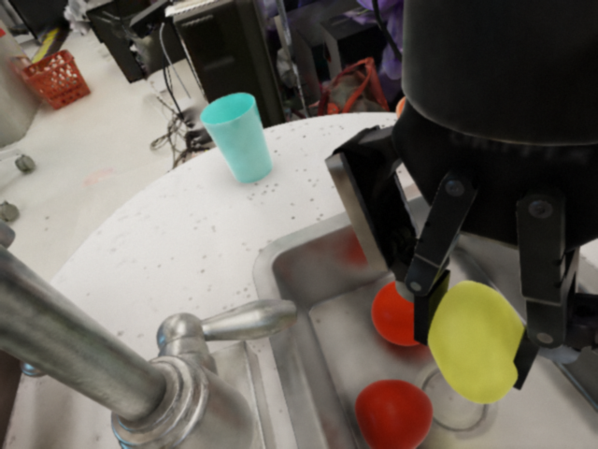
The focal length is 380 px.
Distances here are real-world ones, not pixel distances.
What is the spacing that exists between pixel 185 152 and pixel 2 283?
4.956 ft

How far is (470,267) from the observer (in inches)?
12.02

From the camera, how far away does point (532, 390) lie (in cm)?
23.7

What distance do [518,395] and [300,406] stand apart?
0.142m

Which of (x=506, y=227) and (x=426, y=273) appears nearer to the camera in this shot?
(x=506, y=227)

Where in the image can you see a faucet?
(108, 375)

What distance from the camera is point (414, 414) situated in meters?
0.215

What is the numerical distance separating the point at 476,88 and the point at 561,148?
4.0 cm

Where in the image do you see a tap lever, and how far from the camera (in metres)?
[270,316], 0.205 metres

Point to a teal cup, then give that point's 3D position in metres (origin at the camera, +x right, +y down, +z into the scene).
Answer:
(246, 162), at (-0.045, -0.053, 0.326)

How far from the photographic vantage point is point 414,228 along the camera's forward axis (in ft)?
0.602

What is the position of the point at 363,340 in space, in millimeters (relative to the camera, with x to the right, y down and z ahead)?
(49, 87, 286)

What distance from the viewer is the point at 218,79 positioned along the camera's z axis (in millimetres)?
1023

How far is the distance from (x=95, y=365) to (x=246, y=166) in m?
0.236

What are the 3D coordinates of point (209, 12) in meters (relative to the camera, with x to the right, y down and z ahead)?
(-0.215, -0.510, 0.915)

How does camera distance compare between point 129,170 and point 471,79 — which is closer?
point 471,79

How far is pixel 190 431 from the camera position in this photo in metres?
0.138

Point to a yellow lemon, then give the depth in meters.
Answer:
(468, 314), 0.162 meters

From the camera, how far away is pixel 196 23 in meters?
0.924

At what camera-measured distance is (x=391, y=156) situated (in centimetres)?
14.7

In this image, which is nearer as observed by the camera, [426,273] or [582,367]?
[426,273]
